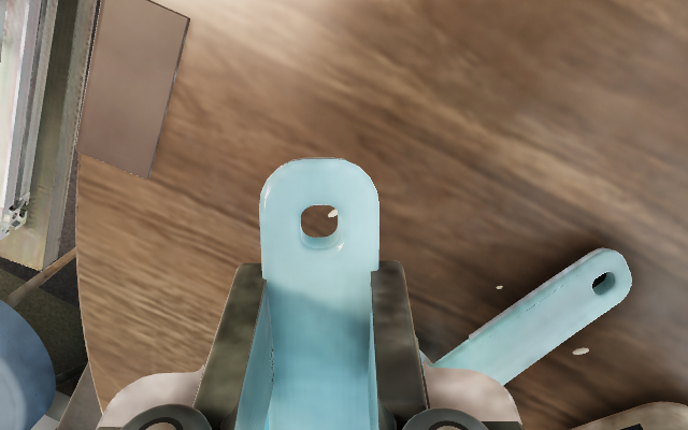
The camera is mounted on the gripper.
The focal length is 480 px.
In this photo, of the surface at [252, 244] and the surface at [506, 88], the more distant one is the surface at [252, 244].
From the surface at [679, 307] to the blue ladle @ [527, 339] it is 0.062 meters.
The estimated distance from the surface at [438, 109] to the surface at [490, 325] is 0.072 meters.
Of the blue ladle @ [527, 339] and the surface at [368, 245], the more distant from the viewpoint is the blue ladle @ [527, 339].
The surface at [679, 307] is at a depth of 0.175 meters.
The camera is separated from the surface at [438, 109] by 0.151 meters.
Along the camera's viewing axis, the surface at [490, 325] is 0.159 meters out.
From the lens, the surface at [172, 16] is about 0.144 meters away.
